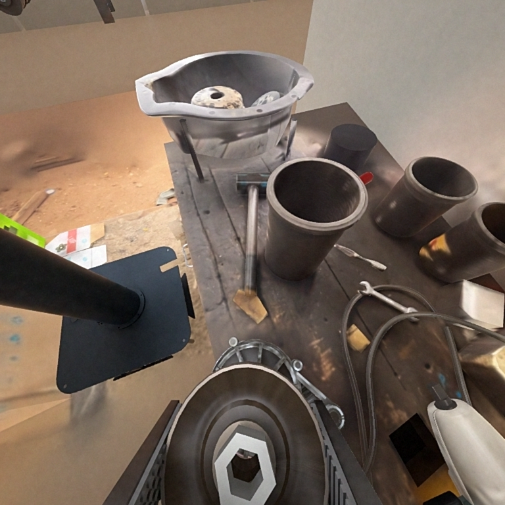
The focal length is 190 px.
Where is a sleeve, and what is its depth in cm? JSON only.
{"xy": [442, 187], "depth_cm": 36.8}
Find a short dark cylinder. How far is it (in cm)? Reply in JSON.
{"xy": [354, 153], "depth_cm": 45.9}
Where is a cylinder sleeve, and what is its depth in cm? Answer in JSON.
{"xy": [329, 187], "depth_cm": 27.7}
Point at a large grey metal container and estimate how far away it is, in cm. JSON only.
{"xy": [222, 131], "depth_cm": 36.7}
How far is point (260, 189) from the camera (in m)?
0.450
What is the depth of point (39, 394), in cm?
77.8
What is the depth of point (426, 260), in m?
0.368
